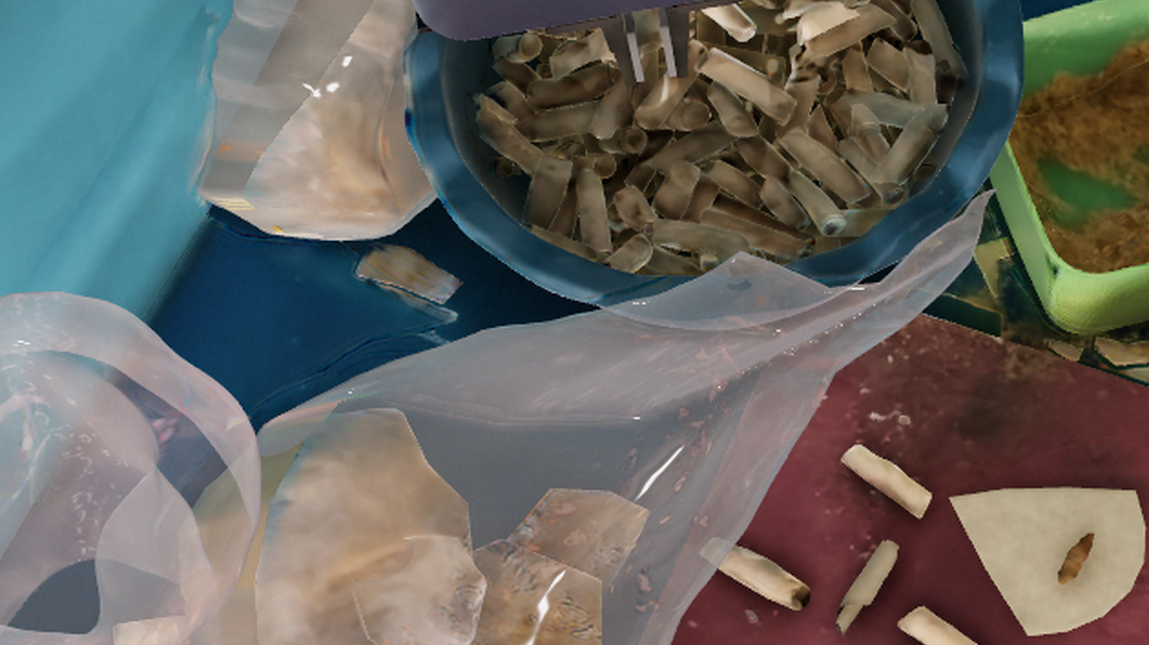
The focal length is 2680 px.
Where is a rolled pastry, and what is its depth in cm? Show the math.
Location: (843, 188)
Edges: (786, 133), (863, 198)
Apparent size = √((863 - 786)² + (198 - 133)²) = 101 px
True size ≈ 4.1 cm
Depth = focal length · true size / apparent size = 2680 · 4.1 / 101 = 108.8 cm
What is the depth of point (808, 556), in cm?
105.9
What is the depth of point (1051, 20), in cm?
110.1
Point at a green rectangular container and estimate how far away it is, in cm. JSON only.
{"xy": [1117, 301], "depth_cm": 106.6}
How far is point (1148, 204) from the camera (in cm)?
111.5
